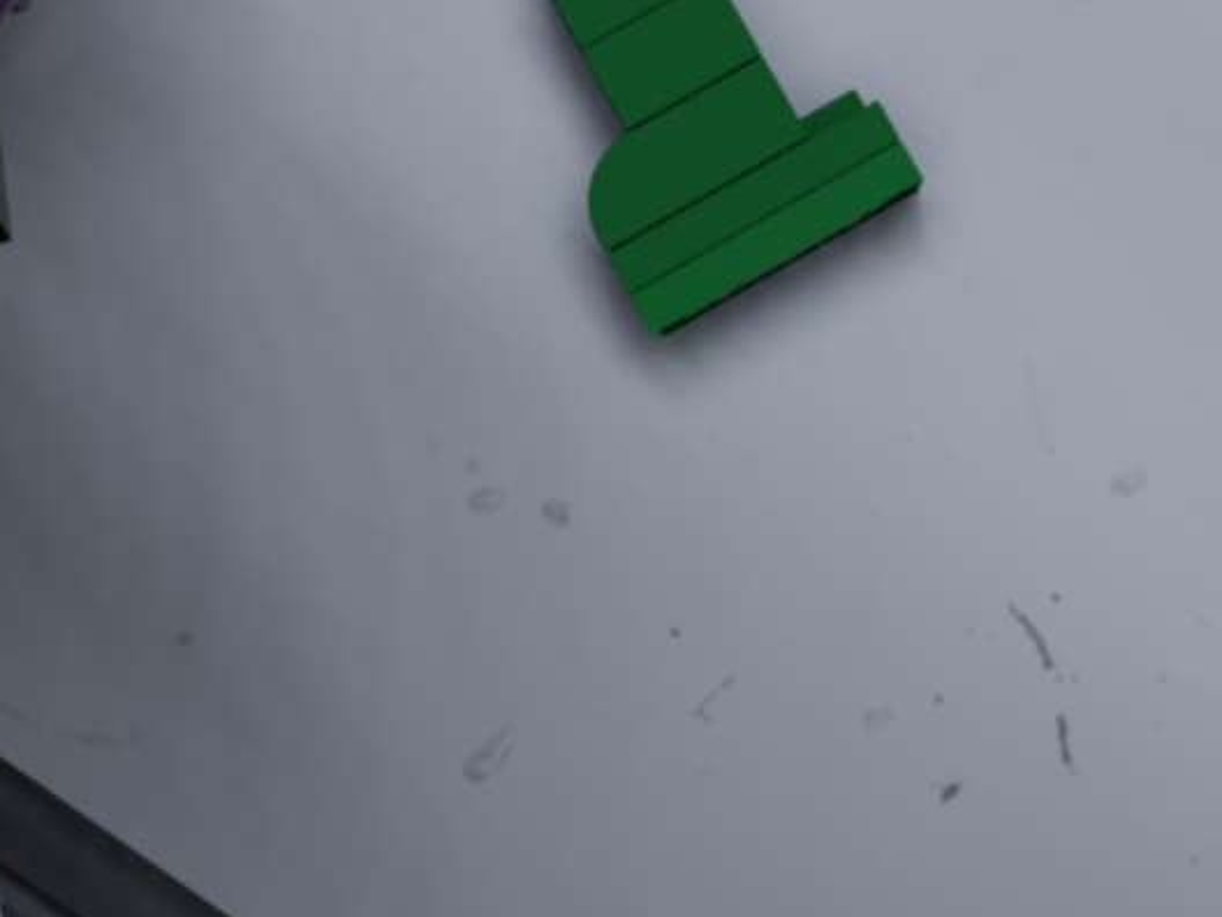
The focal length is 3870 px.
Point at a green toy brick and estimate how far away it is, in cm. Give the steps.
Position in the image: (764, 119)
Opposite edges: (587, 209), (784, 94)
Apparent size = √((784 - 587)² + (209 - 94)²) = 228 px
Real size ≈ 4.6 cm
Depth = focal length · real size / apparent size = 3870 · 4.6 / 228 = 78.1 cm
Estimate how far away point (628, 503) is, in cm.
81.6
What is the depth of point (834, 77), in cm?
82.7
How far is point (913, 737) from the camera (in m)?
0.81
